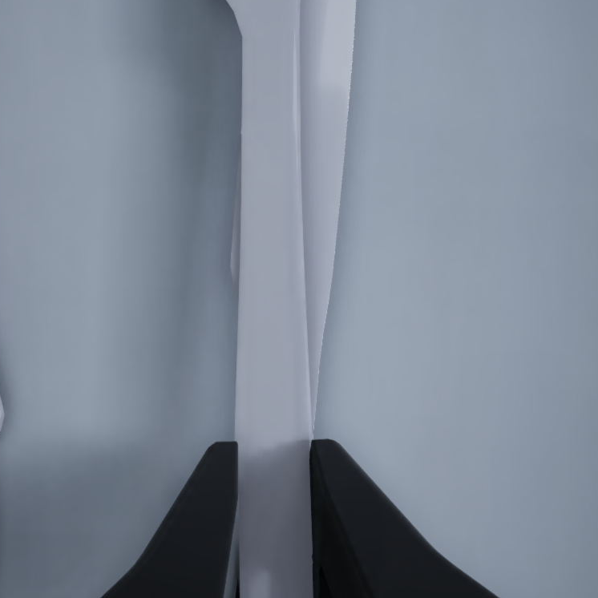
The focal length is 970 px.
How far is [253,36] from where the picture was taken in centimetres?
12.8

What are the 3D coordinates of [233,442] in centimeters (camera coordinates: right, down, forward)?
(-0.7, 1.6, 11.0)

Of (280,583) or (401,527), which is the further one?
(280,583)

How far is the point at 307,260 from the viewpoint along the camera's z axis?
0.12m

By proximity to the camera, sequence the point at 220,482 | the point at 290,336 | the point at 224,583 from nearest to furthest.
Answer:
1. the point at 224,583
2. the point at 220,482
3. the point at 290,336

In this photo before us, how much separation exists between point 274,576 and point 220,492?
0.075 ft

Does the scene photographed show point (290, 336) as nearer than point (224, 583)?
No

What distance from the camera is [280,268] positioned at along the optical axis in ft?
0.39

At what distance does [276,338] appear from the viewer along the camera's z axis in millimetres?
118

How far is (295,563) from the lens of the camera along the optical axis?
0.367 feet

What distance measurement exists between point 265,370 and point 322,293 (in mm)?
13

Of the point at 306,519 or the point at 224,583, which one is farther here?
the point at 306,519

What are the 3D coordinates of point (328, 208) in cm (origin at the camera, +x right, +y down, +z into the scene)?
(0.4, -1.2, 12.6)

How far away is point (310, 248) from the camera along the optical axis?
125 mm

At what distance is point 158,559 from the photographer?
7.9cm

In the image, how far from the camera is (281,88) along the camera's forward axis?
0.411 feet

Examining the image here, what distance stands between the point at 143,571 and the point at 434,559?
0.93 inches

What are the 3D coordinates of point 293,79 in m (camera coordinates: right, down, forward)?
(-0.001, -0.029, 0.125)

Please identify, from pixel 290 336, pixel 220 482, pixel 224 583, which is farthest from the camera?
pixel 290 336

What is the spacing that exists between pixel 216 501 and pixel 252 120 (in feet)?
0.18

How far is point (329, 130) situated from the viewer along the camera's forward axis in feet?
0.42
